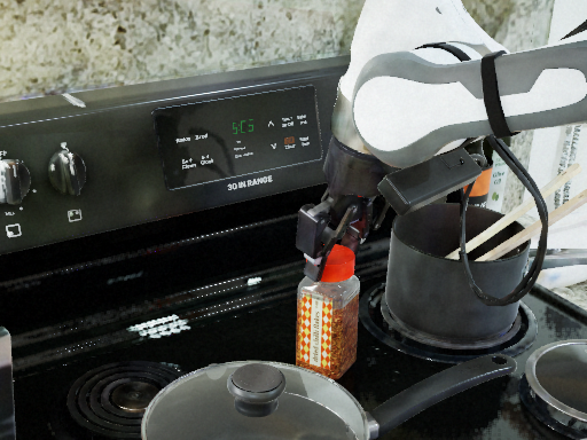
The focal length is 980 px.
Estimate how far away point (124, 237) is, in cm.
125.3
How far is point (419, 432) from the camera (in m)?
1.07
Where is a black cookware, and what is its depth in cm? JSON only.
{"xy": [447, 378], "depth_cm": 97.4}
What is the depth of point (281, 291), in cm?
133.3
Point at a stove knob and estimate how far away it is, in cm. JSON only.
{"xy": [65, 177], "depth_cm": 110.4}
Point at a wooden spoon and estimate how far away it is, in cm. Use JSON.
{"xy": [522, 235], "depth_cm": 123.4}
